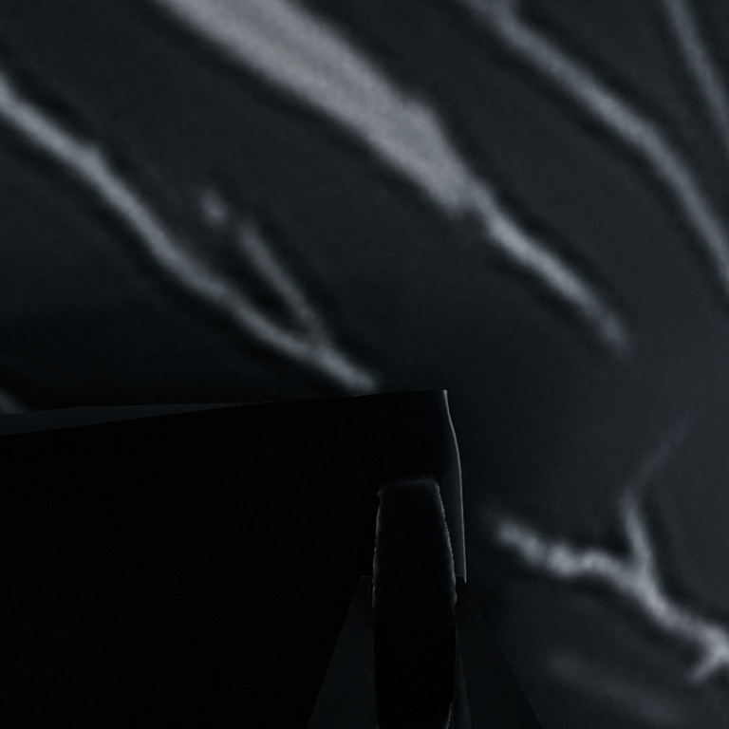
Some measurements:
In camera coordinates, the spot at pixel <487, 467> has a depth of 17cm.
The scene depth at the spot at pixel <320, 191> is 16cm.
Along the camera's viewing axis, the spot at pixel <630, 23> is 17cm out.
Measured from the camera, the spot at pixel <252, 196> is 16cm away.
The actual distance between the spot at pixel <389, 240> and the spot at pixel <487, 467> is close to 5cm.
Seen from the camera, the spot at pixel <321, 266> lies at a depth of 16cm.
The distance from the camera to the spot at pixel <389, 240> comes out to 17cm.
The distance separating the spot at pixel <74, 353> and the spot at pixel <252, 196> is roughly 4cm.
